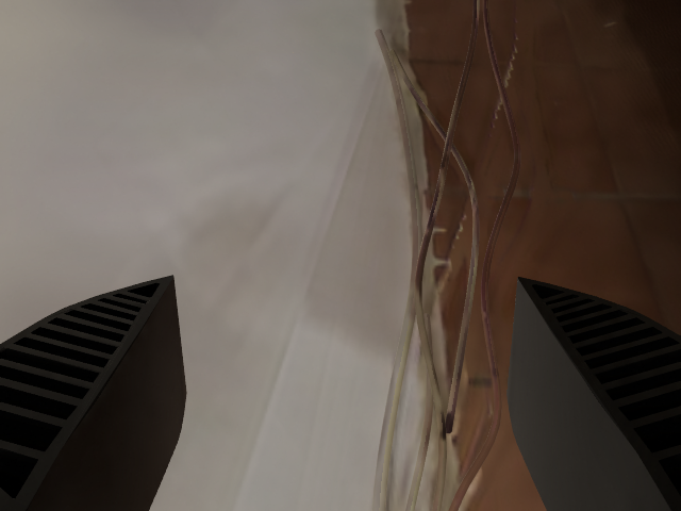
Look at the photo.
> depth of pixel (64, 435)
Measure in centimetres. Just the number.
8.2
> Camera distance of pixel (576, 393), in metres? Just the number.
0.097
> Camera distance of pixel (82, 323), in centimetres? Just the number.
10.7
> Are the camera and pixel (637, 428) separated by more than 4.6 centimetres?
Yep.
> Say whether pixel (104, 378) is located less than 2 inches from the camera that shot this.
Nope.
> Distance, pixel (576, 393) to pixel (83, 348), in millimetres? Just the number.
65
